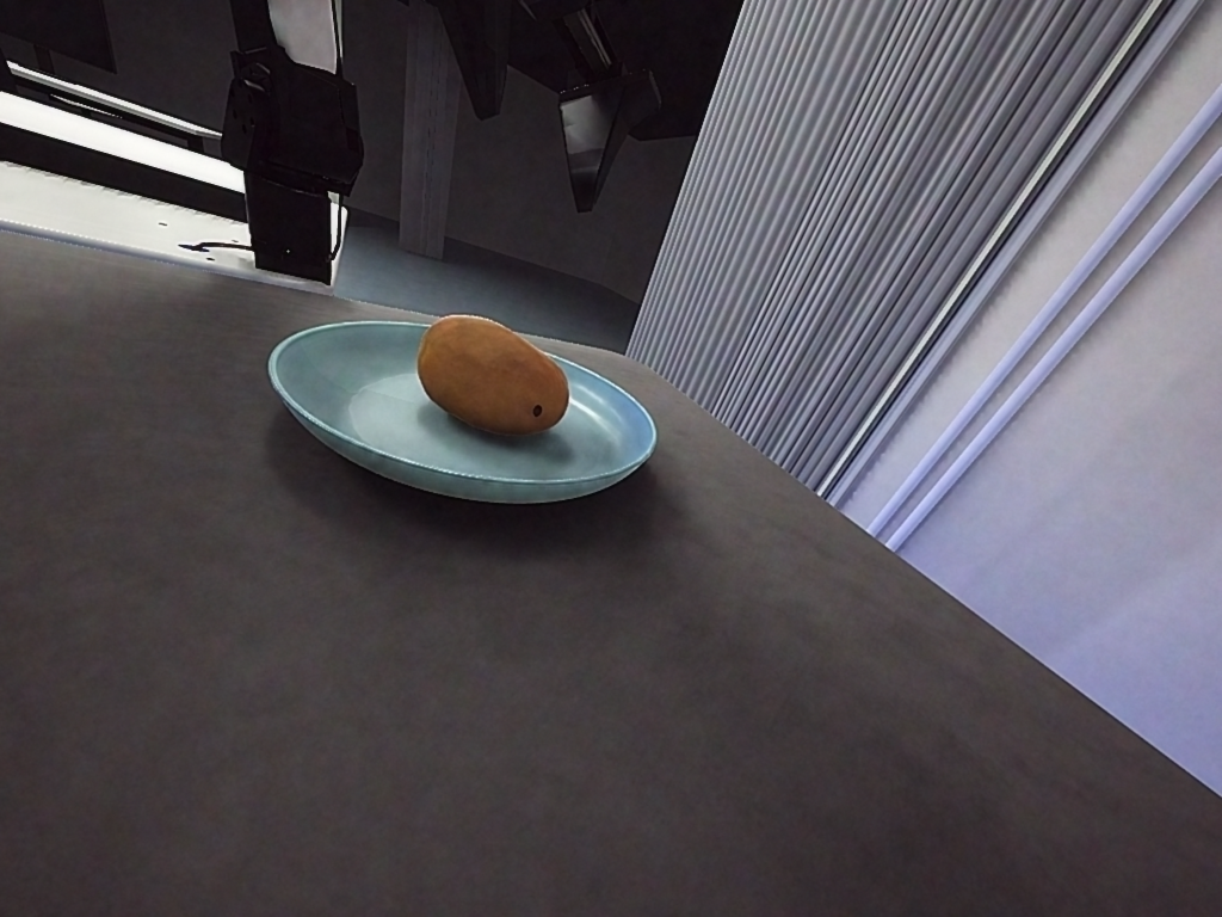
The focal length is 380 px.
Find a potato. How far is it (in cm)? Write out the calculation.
Position in the image: (483, 361)
Opposite edges: (421, 339), (563, 417)
Size in pixels = sqrt((563 - 421)**2 + (417 - 339)**2) = 162 px
Real size ~ 8.5 cm
Distance from the camera = focal length * real size / size in pixels = 380 * 8.5 / 162 = 19.9 cm
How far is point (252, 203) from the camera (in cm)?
32.8
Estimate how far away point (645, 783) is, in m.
0.098
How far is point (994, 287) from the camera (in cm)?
71.5
